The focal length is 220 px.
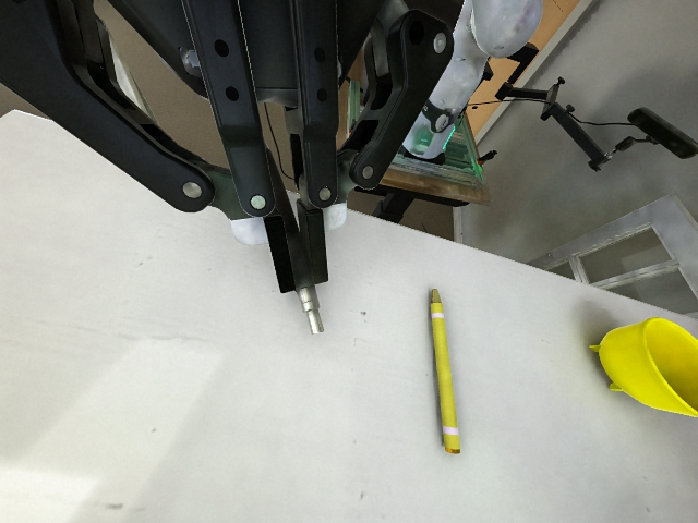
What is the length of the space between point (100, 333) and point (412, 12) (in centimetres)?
18.9

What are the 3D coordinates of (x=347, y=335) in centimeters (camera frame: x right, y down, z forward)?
(-0.1, 4.6, 13.8)

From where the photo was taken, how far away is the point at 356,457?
0.369ft

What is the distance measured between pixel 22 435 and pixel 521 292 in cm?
29.5

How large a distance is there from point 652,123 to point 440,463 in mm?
976

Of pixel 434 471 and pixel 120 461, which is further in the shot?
pixel 434 471

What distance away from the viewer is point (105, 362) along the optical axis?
0.352ft

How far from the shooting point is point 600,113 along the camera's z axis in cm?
90.7

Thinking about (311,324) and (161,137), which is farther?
(311,324)

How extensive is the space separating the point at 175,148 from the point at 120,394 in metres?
0.114

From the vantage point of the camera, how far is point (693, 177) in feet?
2.023

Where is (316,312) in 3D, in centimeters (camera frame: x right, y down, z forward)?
(-1.5, 2.4, 10.6)

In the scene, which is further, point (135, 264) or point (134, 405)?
point (135, 264)

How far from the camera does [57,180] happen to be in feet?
0.460

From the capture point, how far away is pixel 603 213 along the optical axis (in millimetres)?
799

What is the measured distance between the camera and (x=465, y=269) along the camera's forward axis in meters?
0.180

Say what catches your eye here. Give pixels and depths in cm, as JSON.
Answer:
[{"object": "yellow bowl", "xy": [638, 361], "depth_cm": 14.0}, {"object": "yellow crayon", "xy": [449, 423], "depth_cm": 12.1}]

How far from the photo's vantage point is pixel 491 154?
787 mm
